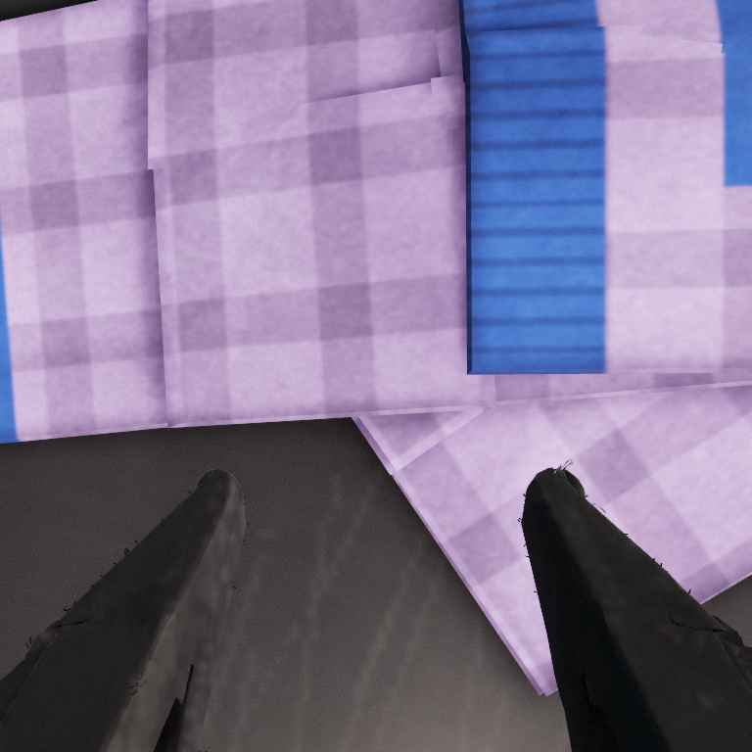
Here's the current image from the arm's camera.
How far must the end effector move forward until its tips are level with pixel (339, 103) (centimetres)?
13.3 centimetres

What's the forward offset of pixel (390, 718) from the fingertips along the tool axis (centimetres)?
2.6 centimetres

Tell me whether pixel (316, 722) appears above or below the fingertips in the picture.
Below

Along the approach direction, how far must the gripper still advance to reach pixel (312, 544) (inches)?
2.5 inches

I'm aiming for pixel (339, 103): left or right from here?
Left

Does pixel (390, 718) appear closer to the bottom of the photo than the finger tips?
Yep

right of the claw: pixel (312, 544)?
Nope

